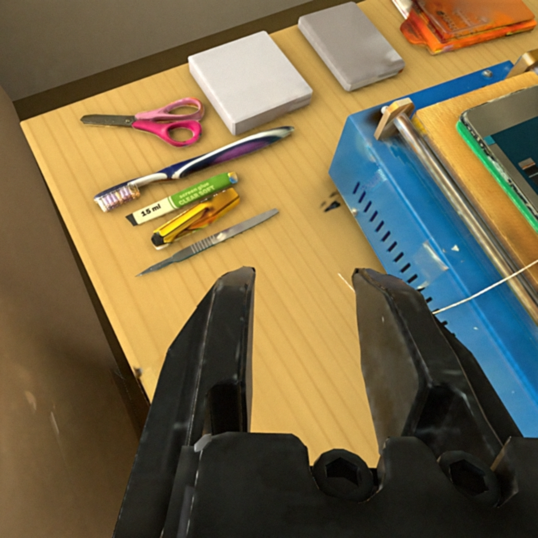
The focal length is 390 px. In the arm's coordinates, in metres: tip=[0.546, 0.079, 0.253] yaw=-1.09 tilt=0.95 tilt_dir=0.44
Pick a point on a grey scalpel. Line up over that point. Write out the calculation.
Grey scalpel: pixel (226, 233)
Spot straight below the gripper: (261, 367)
Offset right in the picture ≈ -0.036 m
Offset up in the picture ≈ 0.115 m
Picture right, in the arm's axes = (cos(yaw), sin(yaw)) = (cos(-1.09), sin(-1.09)) = (0.462, -0.887)
Picture up, in the arm's axes = (-sin(yaw), cos(yaw)) = (0.887, 0.462)
Move = offset right * picture right + offset up * picture up = -0.036 * (0.462, -0.887) + 0.115 * (0.887, 0.462) = (0.085, 0.085) m
Target = tip + move = (0.546, 0.079) + (0.085, 0.085) = (0.631, 0.164) m
Length of the move = sqrt(0.085^2 + 0.085^2) = 0.120 m
Lined up before moving (within 0.02 m)? 0.120 >= 0.02, so no
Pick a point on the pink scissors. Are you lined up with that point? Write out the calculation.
Pink scissors: pixel (155, 127)
Spot straight below the gripper: (261, 367)
Offset right in the picture ≈ -0.112 m
Offset up in the picture ≈ 0.221 m
Picture right, in the arm's axes = (cos(yaw), sin(yaw)) = (cos(-1.09), sin(-1.09)) = (0.462, -0.887)
Picture up, in the arm's axes = (-sin(yaw), cos(yaw)) = (0.887, 0.462)
Move = offset right * picture right + offset up * picture up = -0.112 * (0.462, -0.887) + 0.221 * (0.887, 0.462) = (0.144, 0.201) m
Target = tip + move = (0.546, 0.079) + (0.144, 0.201) = (0.690, 0.280) m
Length of the move = sqrt(0.144^2 + 0.201^2) = 0.247 m
Lined up (within 0.02 m)? 0.247 >= 0.02, so no
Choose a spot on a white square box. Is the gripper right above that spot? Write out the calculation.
White square box: pixel (255, 99)
Spot straight below the gripper: (261, 367)
Offset right in the picture ≈ -0.018 m
Offset up in the picture ≈ 0.254 m
Picture right, in the arm's axes = (cos(yaw), sin(yaw)) = (cos(-1.09), sin(-1.09)) = (0.462, -0.887)
Picture up, in the arm's axes = (-sin(yaw), cos(yaw)) = (0.887, 0.462)
Move = offset right * picture right + offset up * picture up = -0.018 * (0.462, -0.887) + 0.254 * (0.887, 0.462) = (0.217, 0.133) m
Target = tip + move = (0.546, 0.079) + (0.217, 0.133) = (0.763, 0.212) m
Length of the move = sqrt(0.217^2 + 0.133^2) = 0.255 m
Lined up (within 0.02 m)? 0.255 >= 0.02, so no
